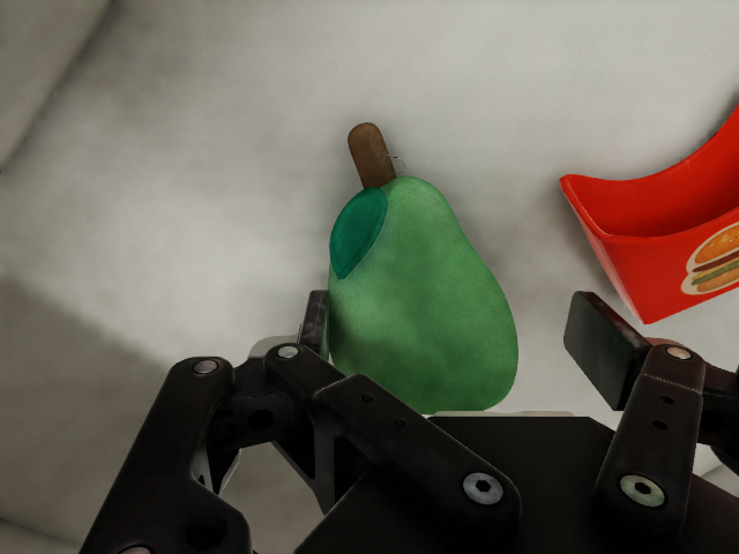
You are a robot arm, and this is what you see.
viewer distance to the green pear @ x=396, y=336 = 14 centimeters
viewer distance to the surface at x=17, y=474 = 23 centimeters
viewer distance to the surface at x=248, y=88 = 15 centimeters
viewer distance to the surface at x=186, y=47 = 14 centimeters
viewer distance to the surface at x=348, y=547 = 7 centimeters
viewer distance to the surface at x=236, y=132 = 15 centimeters
